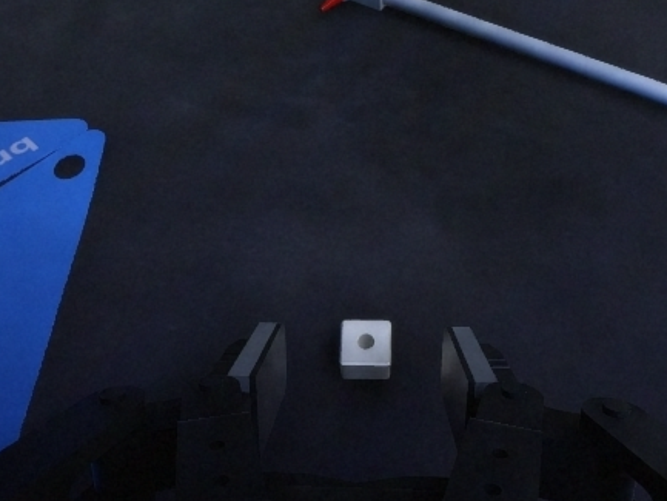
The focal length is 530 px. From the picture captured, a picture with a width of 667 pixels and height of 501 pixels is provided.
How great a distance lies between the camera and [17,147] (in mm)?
255

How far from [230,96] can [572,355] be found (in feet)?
0.650

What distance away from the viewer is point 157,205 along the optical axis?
23.0 cm

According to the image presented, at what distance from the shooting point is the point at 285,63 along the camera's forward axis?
0.941 feet

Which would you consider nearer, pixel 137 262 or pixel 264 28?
pixel 137 262

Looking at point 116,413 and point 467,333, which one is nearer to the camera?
point 116,413

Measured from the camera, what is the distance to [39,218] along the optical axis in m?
0.228

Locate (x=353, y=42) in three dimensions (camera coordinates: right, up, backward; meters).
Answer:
(0.011, 0.113, -0.296)

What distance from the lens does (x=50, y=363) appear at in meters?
0.187

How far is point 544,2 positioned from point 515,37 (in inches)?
2.29

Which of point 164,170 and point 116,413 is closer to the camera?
point 116,413

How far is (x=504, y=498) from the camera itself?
0.069m

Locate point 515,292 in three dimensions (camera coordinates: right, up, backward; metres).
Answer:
(0.068, -0.016, -0.196)

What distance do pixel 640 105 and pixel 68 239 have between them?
0.872 feet

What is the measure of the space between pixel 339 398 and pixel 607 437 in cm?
9.5

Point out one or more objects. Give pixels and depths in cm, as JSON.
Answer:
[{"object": "small white block", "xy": [351, 358], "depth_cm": 16.9}]

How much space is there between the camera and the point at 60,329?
0.195 m

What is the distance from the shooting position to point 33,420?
17.5cm
